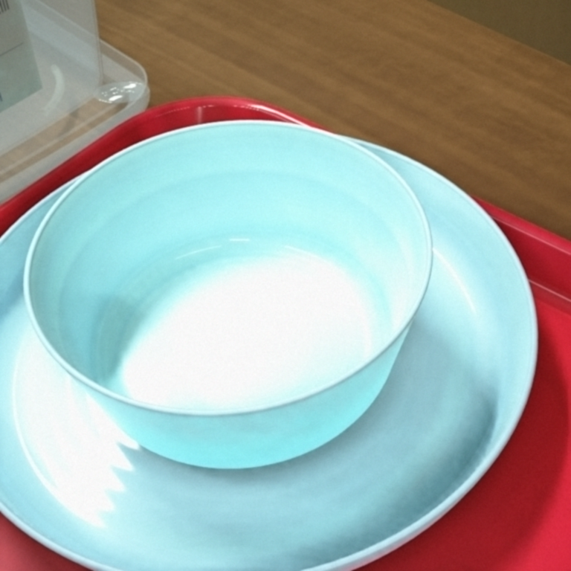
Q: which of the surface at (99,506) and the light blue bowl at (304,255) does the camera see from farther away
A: light blue bowl at (304,255)
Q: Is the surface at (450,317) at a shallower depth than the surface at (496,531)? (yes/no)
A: No.
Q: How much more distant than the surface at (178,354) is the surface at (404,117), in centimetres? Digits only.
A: 10.4
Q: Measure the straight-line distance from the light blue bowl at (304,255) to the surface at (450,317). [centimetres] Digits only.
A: 5.6
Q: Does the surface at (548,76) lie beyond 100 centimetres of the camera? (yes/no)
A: No.
